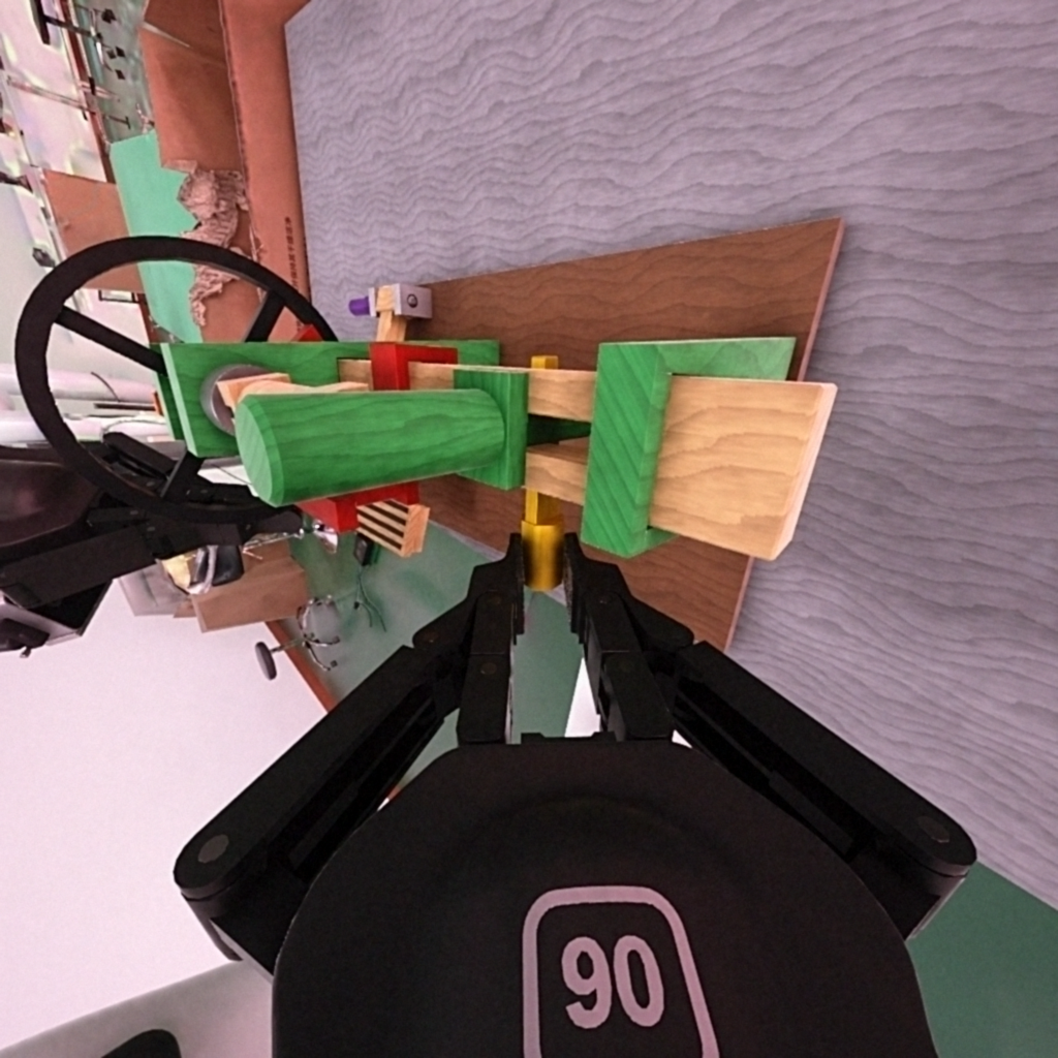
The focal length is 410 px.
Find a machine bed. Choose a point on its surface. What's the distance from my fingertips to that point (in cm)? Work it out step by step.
Where the fingertips would meet: pixel (542, 552), depth: about 16.8 cm
Machine bed: pixel (755, 438), depth: about 7.8 cm
Ahead = object depth - fingertip depth = 7.8 - 16.8 = -9.0 cm
Right of the fingertips: about 3.8 cm
Down from the fingertips: about -2.7 cm
Straight-line distance = sqrt(ahead^2 + right^2 + down^2) = sqrt((-9.0)^2 + 3.8^2 + (-2.7)^2) = 10.1 cm
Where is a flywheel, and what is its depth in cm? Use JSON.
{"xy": [70, 272], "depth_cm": 13.7}
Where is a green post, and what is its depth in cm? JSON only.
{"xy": [446, 438], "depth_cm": 9.9}
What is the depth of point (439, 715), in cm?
10.3
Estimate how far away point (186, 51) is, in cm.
49.2
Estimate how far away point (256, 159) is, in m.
0.366
